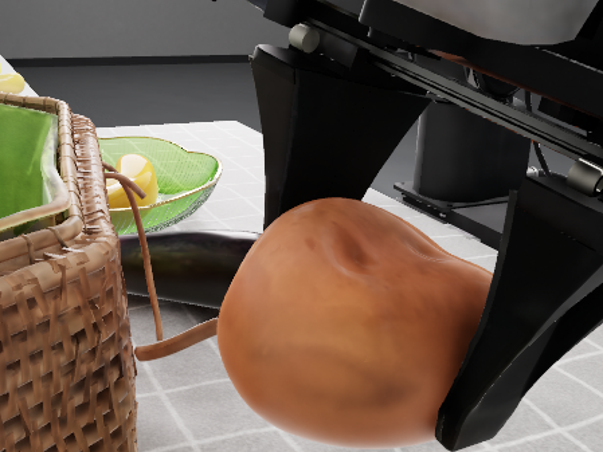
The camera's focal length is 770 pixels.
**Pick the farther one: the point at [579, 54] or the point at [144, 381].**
Farther: the point at [144, 381]

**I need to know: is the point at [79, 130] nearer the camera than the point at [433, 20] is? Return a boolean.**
False

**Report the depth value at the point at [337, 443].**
I'd estimate 17.9 cm.

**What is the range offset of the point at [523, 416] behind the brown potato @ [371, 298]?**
About 18.2 cm.

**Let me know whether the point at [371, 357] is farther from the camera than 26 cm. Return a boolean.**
False

